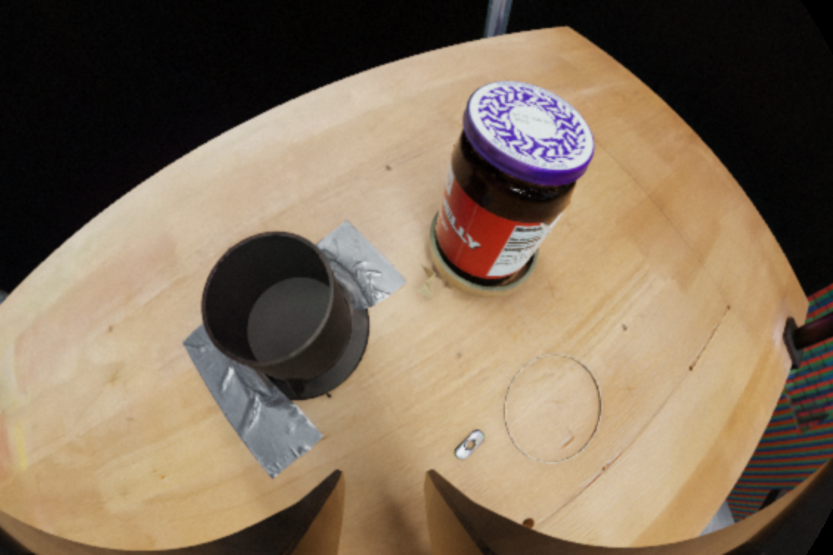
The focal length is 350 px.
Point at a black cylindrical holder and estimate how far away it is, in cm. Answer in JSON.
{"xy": [294, 298], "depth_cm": 24.7}
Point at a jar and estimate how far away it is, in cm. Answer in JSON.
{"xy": [504, 207], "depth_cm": 15.5}
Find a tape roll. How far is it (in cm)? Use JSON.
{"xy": [496, 292], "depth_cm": 23.0}
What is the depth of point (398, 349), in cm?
23.5
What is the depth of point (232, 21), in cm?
42.3
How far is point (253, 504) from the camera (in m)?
0.194
